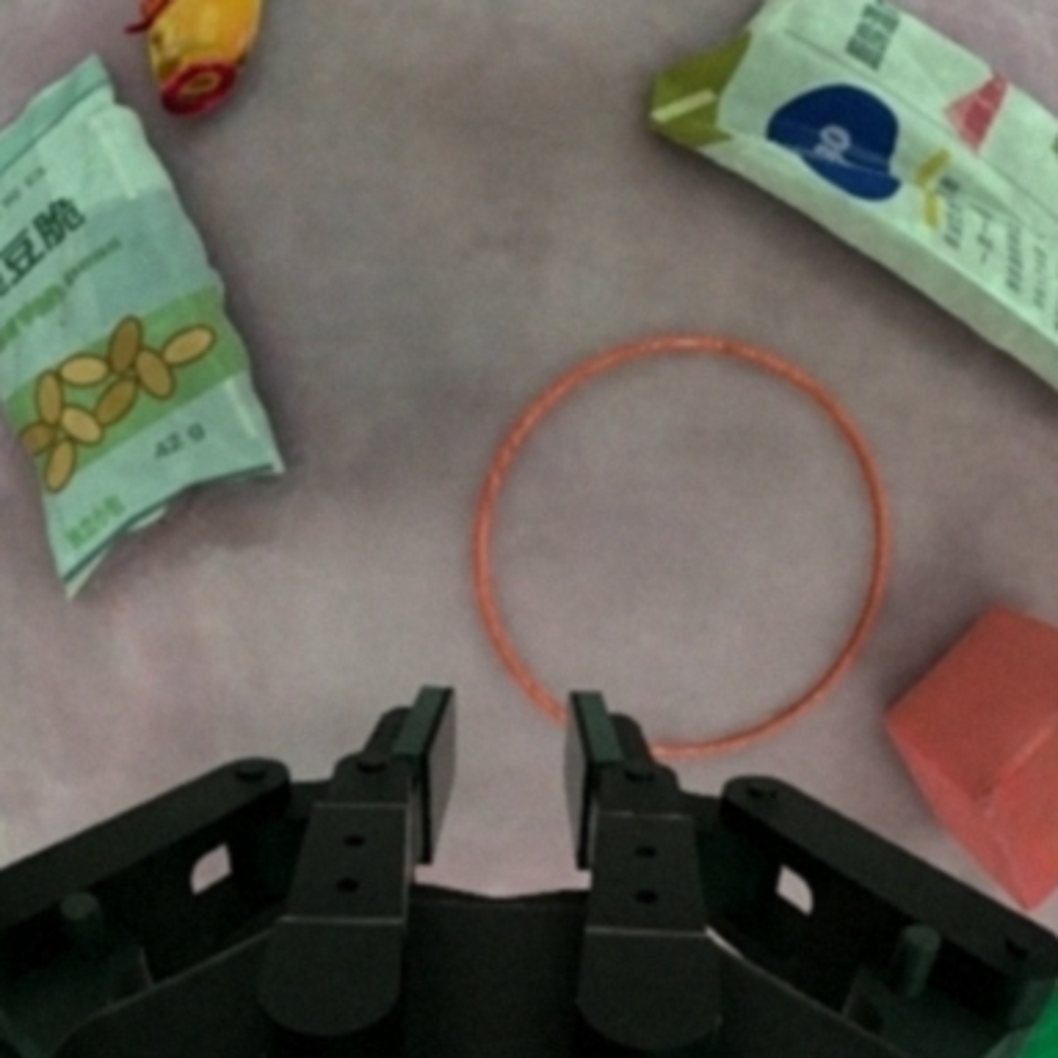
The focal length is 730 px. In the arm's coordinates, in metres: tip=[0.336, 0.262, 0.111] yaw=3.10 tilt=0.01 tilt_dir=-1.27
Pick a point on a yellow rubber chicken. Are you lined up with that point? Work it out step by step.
Yellow rubber chicken: pixel (197, 12)
Going straight down, the gripper lands at: (518, 626)
Error right in the picture ≈ -0.114 m
Error up in the picture ≈ 0.211 m
Picture right, in the arm's axes = (cos(yaw), sin(yaw)) = (cos(3.10), sin(3.10)) = (-0.999, 0.042)
Picture up, in the arm's axes = (-sin(yaw), cos(yaw)) = (-0.042, -0.999)
Move = error right × picture right + error up × picture up = -0.114 × (-0.999, 0.042) + 0.211 × (-0.042, -0.999) = (0.105, -0.216) m
Target = tip + move = (0.336, 0.262) + (0.105, -0.216) = (0.441, 0.046) m
Length of the move = √(0.105² + (-0.216)²) = 0.240 m
Lined up (within 0.02 m)? 0.240 ≥ 0.02, so no
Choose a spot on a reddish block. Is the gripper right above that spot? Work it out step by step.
Reddish block: pixel (1048, 747)
Going straight down, the gripper lands at: (518, 626)
Error right in the picture ≈ 0.163 m
Error up in the picture ≈ -0.017 m
Picture right, in the arm's axes = (cos(yaw), sin(yaw)) = (cos(3.10), sin(3.10)) = (-0.999, 0.042)
Picture up, in the arm's axes = (-sin(yaw), cos(yaw)) = (-0.042, -0.999)
Move = error right × picture right + error up × picture up = 0.163 × (-0.999, 0.042) + (-0.017) × (-0.042, -0.999) = (-0.162, 0.024) m
Target = tip + move = (0.336, 0.262) + (-0.162, 0.024) = (0.174, 0.286) m
Length of the move = √((-0.162)² + 0.024²) = 0.164 m
Lined up (within 0.02 m)? 0.164 ≥ 0.02, so no
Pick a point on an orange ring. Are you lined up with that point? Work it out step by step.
Orange ring: pixel (871, 606)
Going straight down, the gripper lands at: (518, 626)
Error right in the picture ≈ 0.126 m
Error up in the picture ≈ 0.011 m
Picture right, in the arm's axes = (cos(yaw), sin(yaw)) = (cos(3.10), sin(3.10)) = (-0.999, 0.042)
Picture up, in the arm's axes = (-sin(yaw), cos(yaw)) = (-0.042, -0.999)
Move = error right × picture right + error up × picture up = 0.126 × (-0.999, 0.042) + 0.011 × (-0.042, -0.999) = (-0.126, -0.006) m
Target = tip + move = (0.336, 0.262) + (-0.126, -0.006) = (0.210, 0.256) m
Length of the move = √((-0.126)² + (-0.006)²) = 0.126 m
Lined up (within 0.02 m)? 0.126 ≥ 0.02, so no
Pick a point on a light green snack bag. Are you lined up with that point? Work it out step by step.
Light green snack bag: pixel (45, 208)
Going straight down, the gripper lands at: (518, 626)
Error right in the picture ≈ -0.172 m
Error up in the picture ≈ 0.149 m
Picture right, in the arm's axes = (cos(yaw), sin(yaw)) = (cos(3.10), sin(3.10)) = (-0.999, 0.042)
Picture up, in the arm's axes = (-sin(yaw), cos(yaw)) = (-0.042, -0.999)
Move = error right × picture right + error up × picture up = -0.172 × (-0.999, 0.042) + 0.149 × (-0.042, -0.999) = (0.166, -0.156) m
Target = tip + move = (0.336, 0.262) + (0.166, -0.156) = (0.502, 0.106) m
Length of the move = √(0.166² + (-0.156)²) = 0.228 m
Lined up (within 0.02 m)? 0.228 ≥ 0.02, so no
